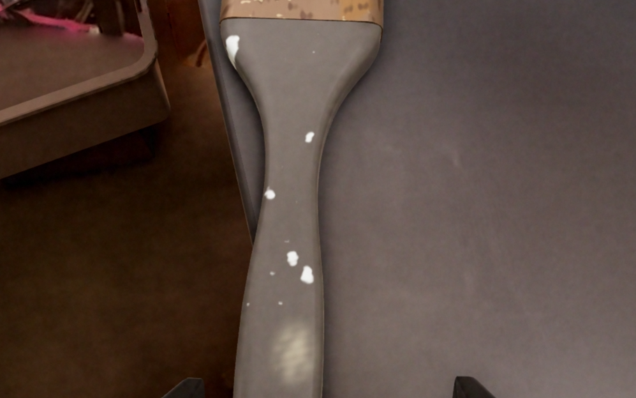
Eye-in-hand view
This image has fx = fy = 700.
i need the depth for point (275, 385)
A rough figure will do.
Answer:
14 cm
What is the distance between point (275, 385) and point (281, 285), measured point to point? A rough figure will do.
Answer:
2 cm
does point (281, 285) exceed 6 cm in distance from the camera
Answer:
yes
